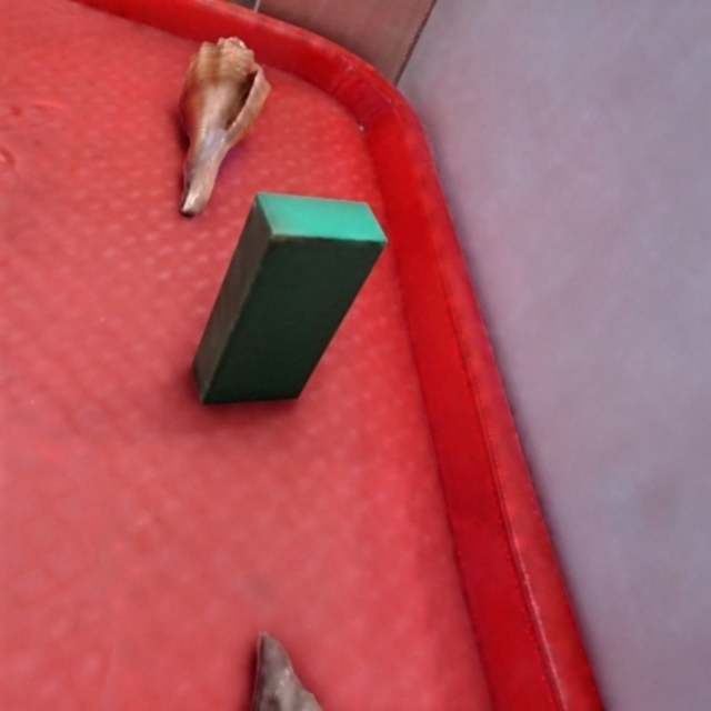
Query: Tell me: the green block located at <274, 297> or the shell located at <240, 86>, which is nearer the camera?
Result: The green block
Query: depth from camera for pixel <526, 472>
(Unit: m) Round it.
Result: 0.20 meters
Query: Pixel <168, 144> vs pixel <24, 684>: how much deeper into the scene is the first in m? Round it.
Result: 0.12 meters
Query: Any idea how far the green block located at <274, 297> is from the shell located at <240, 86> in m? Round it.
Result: 0.13 meters
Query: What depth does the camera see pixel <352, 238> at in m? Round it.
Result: 0.16 meters
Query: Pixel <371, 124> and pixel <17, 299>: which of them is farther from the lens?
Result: Pixel <371, 124>
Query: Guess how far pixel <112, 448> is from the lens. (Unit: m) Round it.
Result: 0.17 meters
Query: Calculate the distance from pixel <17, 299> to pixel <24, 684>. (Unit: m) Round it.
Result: 0.10 meters
